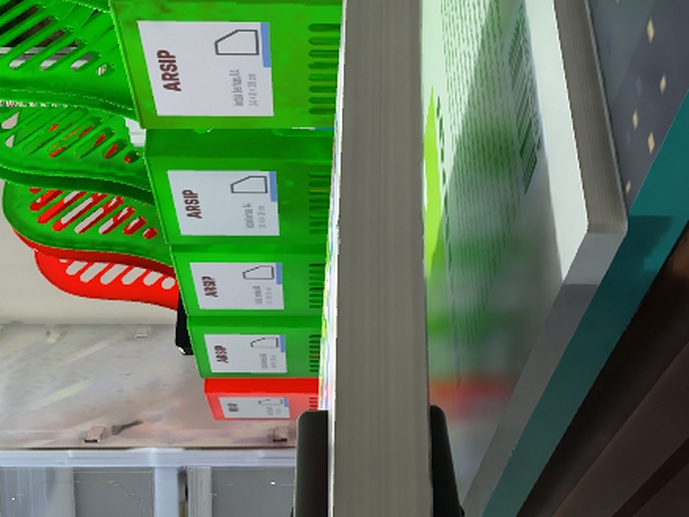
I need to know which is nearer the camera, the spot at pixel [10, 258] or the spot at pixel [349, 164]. spot at pixel [349, 164]
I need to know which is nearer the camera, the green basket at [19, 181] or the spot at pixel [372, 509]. spot at pixel [372, 509]
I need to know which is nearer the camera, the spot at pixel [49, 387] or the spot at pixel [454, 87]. spot at pixel [454, 87]
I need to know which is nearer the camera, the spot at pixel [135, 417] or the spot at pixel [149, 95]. spot at pixel [149, 95]
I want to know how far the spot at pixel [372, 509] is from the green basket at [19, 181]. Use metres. 0.601
